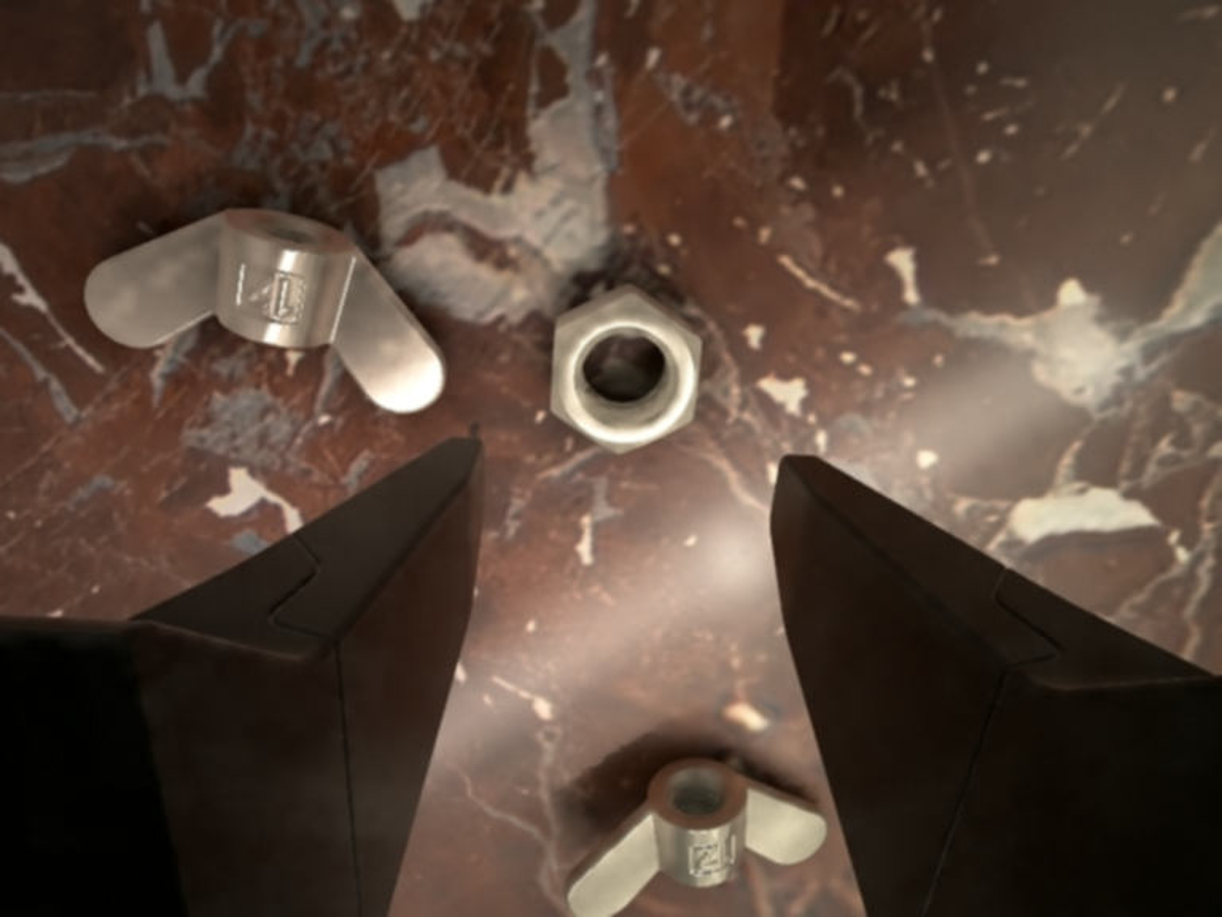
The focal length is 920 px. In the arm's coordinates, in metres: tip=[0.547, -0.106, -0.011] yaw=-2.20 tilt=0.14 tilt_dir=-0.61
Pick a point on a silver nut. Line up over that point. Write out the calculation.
Silver nut: at (613, 304)
Where the gripper would land: (616, 382)
Offset right in the image ≈ -0.003 m
Offset up in the image ≈ 0.015 m
Image right, in the arm's axes = (cos(yaw), sin(yaw)) = (cos(-2.20), sin(-2.20)) = (-0.589, -0.808)
Image up, in the arm's axes = (-sin(yaw), cos(yaw)) = (0.808, -0.589)
Move = offset right × image right + offset up × image up = -0.003 × (-0.589, -0.808) + 0.015 × (0.808, -0.589) = (0.014, -0.006) m
New position = tip + move = (0.547, -0.106) + (0.014, -0.006) = (0.561, -0.112) m
Distance to move = √(0.014² + (-0.006)²) = 0.015 m
Lined up before the move (within 0.02 m)? 0.015 < 0.02, so yes
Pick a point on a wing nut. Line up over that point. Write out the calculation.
Wing nut: at (667, 827)
Where the gripper would land: (616, 382)
Offset right in the image ≈ 0.014 m
Offset up in the image ≈ -0.080 m
Image right, in the arm's axes = (cos(yaw), sin(yaw)) = (cos(-2.20), sin(-2.20)) = (-0.589, -0.808)
Image up, in the arm's axes = (-sin(yaw), cos(yaw)) = (0.808, -0.589)
Move = offset right × image right + offset up × image up = 0.014 × (-0.589, -0.808) + (-0.080) × (0.808, -0.589) = (-0.073, 0.036) m
New position = tip + move = (0.547, -0.106) + (-0.073, 0.036) = (0.474, -0.070) m
Distance to move = √((-0.073)² + 0.036²) = 0.081 m
Lined up before the move (within 0.02 m)? 0.081 ≥ 0.02, so no
